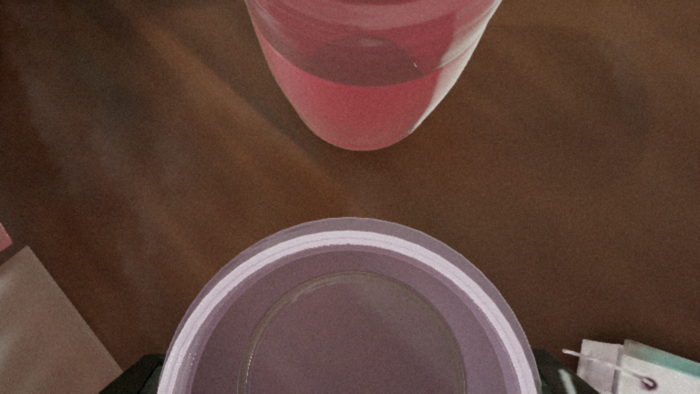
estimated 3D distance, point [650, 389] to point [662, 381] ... 0.5 cm
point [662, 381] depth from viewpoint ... 16.2 cm
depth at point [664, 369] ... 16.3 cm
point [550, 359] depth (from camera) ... 9.3 cm
